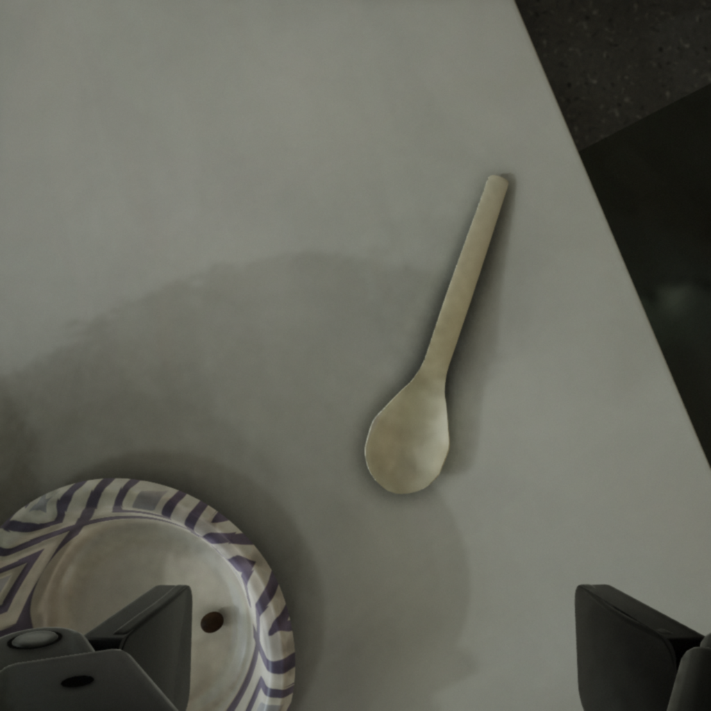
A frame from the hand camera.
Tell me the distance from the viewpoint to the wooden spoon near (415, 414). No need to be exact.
The wooden spoon near (415, 414) sits about 28 cm away.

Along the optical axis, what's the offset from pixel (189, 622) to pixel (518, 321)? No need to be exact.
Pixel (518, 321) sits 17 cm further back.

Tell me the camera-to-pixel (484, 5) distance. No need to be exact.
Approximately 28 cm.

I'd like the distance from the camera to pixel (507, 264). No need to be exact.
Close to 28 cm.

